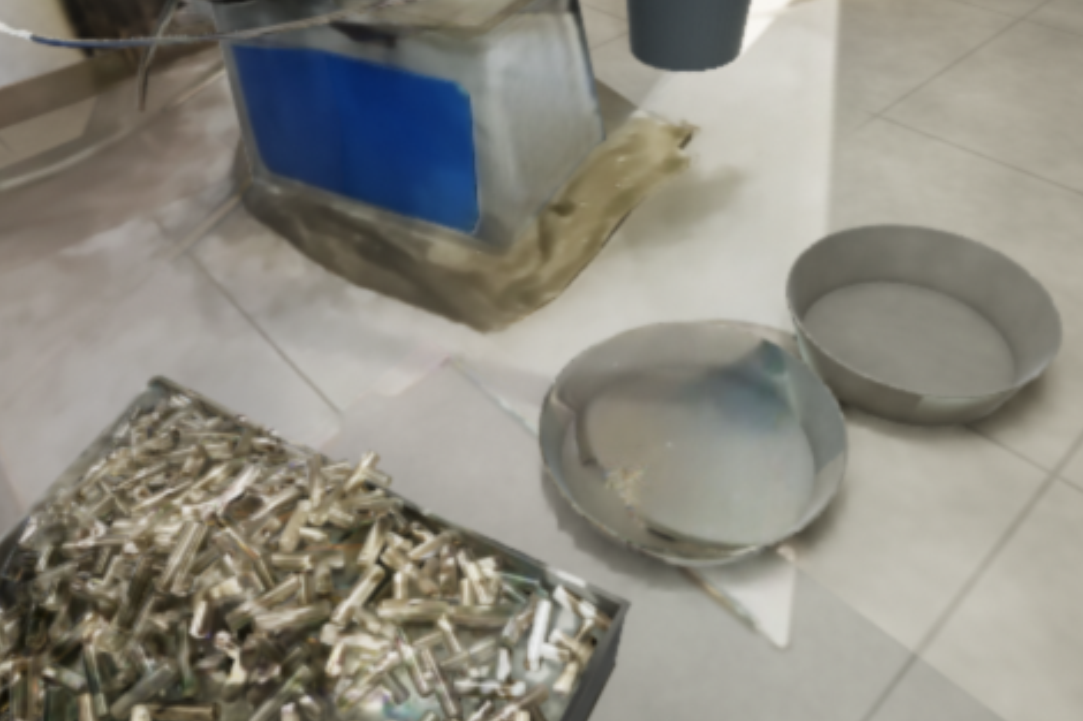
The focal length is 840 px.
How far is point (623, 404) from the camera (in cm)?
107.1
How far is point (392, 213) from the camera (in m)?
1.302
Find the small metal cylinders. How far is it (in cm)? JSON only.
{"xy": [376, 673], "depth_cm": 53.5}
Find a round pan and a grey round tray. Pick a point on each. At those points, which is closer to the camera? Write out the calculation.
Round pan: pixel (934, 339), depth ≈ 114.2 cm
Grey round tray: pixel (733, 448), depth ≈ 101.6 cm
Depths: 101.6 < 114.2
Closer to the camera: grey round tray
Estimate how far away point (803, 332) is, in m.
1.041
